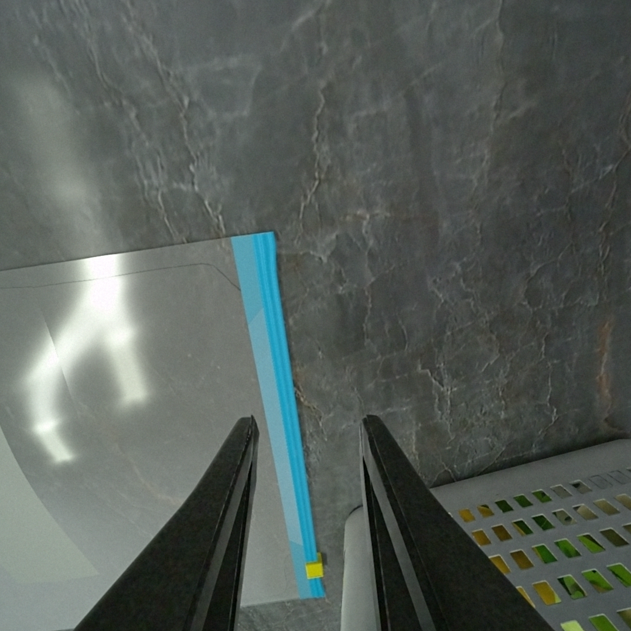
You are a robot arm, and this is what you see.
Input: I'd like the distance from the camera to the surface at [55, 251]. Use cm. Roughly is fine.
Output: Around 12 cm
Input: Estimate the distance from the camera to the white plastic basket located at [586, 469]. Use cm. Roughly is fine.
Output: Around 19 cm
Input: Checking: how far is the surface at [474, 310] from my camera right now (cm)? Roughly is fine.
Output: Around 16 cm
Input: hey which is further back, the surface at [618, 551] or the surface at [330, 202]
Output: The surface at [618, 551]
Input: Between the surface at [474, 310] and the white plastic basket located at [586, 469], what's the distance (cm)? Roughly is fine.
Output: Around 12 cm
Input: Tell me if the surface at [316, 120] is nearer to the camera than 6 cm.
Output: Nope
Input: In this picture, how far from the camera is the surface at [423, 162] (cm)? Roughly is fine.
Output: Around 12 cm
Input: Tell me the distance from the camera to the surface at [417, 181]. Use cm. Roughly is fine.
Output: Around 13 cm
